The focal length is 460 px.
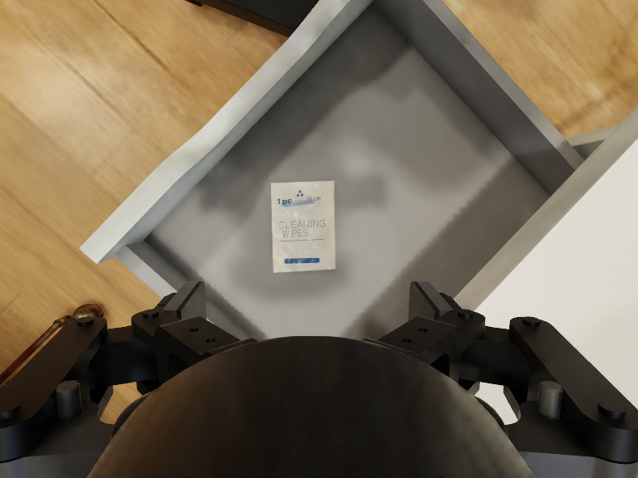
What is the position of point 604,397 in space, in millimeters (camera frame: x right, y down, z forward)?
(62, 34, 103)

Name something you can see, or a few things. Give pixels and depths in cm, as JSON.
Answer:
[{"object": "small cleaning wipe sachet", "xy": [297, 233], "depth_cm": 41.6}]

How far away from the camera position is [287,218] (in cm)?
41.3

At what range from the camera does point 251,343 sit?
7.0cm

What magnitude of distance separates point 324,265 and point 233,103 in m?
0.166

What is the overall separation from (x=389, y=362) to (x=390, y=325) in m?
0.382

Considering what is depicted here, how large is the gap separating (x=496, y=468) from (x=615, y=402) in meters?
0.064

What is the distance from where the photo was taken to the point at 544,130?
38.5cm

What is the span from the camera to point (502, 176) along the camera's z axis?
17.60 inches

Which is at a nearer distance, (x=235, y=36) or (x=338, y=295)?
(x=338, y=295)

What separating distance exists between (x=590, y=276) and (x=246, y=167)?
27.6cm

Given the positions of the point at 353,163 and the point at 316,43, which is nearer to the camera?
the point at 316,43

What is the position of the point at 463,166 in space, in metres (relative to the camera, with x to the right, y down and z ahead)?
(0.135, -0.069, 0.440)

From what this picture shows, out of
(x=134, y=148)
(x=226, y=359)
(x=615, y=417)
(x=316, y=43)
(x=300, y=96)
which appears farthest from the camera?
(x=134, y=148)

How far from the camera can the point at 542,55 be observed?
109.3 cm

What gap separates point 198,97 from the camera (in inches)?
38.53

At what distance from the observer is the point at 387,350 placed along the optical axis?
0.070 m

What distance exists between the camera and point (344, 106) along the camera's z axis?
1.372ft
